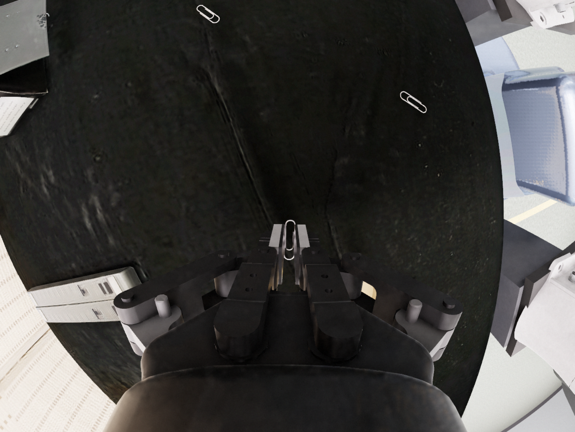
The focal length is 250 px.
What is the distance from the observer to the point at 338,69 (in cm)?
17.3

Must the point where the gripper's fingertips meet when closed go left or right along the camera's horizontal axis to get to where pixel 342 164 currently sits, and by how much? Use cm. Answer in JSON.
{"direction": "right", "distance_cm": 4.3}

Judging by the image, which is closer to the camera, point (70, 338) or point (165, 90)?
point (165, 90)

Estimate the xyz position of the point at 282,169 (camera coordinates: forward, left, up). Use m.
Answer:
(0.199, 0.004, 0.037)

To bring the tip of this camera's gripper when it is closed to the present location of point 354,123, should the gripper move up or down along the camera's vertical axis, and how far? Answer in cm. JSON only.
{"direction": "up", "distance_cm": 9.1}

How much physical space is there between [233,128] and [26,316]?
2.761ft

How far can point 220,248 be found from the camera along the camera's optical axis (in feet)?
0.724

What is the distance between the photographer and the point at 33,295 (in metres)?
0.237

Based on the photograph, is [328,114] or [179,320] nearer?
[179,320]

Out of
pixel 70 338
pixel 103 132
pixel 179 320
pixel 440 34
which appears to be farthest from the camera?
pixel 70 338

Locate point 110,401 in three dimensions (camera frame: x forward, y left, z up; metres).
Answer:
(0.436, 0.491, -0.512)

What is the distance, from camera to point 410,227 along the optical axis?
0.695ft

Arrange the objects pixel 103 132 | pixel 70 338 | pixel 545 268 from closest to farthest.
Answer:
pixel 103 132, pixel 545 268, pixel 70 338

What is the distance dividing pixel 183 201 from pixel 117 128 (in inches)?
3.89

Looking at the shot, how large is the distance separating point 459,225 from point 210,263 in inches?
9.11

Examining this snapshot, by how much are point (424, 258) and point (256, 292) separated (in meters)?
0.207

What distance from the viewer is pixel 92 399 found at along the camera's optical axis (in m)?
0.407

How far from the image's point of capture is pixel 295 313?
7.5 centimetres

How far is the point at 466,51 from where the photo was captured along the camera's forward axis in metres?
0.159

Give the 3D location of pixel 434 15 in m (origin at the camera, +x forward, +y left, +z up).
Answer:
(0.150, -0.135, 0.183)

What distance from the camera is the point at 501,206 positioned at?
8.01 inches

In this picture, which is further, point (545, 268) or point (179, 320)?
point (545, 268)

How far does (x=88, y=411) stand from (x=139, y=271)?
60.8cm

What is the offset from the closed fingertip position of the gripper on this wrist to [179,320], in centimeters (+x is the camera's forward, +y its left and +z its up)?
(-7.6, 4.0, -2.0)

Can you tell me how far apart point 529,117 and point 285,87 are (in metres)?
0.395

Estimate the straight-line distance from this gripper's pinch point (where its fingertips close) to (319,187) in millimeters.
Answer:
67

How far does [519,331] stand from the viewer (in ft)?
0.782
